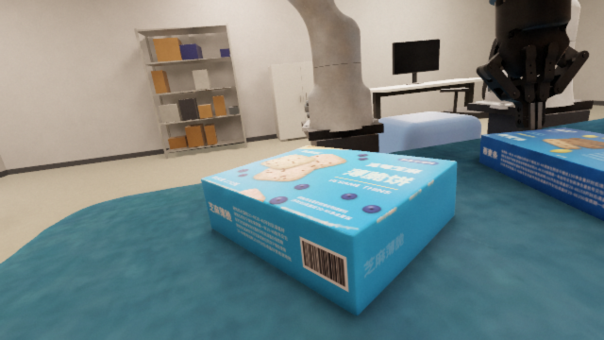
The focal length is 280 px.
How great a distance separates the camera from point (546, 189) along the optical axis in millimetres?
260

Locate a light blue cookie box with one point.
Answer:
(342, 249)

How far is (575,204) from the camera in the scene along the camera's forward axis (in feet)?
0.762

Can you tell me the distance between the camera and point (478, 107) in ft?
2.627

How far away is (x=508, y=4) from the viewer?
0.347 meters

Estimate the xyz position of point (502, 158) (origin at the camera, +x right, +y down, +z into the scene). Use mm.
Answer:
(226, -13, 319)

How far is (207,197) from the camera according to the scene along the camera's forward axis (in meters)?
0.249

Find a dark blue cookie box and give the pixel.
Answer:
[558, 171]

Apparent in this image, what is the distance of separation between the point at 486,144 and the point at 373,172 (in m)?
0.219

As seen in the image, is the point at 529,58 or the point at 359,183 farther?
the point at 529,58

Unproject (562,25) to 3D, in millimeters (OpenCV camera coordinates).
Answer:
(323, -178, 350)

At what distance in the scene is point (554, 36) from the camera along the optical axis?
0.351 meters

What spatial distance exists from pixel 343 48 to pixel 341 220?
0.526m

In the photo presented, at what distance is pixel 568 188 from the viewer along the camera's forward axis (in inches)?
9.33

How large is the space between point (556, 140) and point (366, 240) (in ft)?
0.940

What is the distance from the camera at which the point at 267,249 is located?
7.73 inches

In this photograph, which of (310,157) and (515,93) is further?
(515,93)

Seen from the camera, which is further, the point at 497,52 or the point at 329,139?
the point at 329,139

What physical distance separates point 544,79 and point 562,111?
431mm
